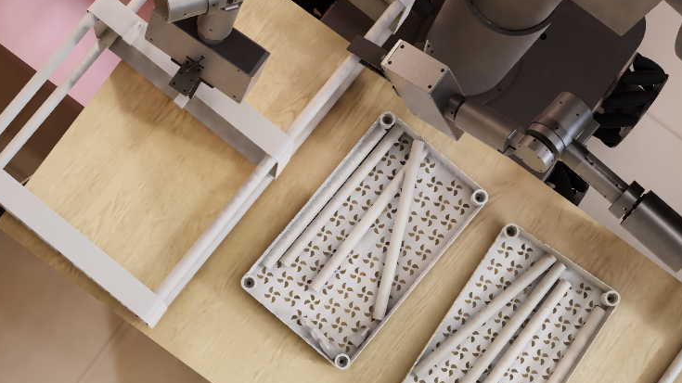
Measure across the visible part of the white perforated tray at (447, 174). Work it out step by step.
Actual size: about 33.5 cm
Edges: (290, 328), (438, 152)
Apparent size = sqrt((438 - 290)^2 + (328 - 152)^2) = 230 px
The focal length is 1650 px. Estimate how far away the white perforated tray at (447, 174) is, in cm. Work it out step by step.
Distance = focal length * actual size / apparent size = 1650 * 33.5 / 230 = 240.3 cm
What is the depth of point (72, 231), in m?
2.177
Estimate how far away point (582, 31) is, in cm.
298.7
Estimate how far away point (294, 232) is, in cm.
237.1
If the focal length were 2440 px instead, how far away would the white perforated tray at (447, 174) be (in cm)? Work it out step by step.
Distance = focal length * actual size / apparent size = 2440 * 33.5 / 230 = 355.4 cm
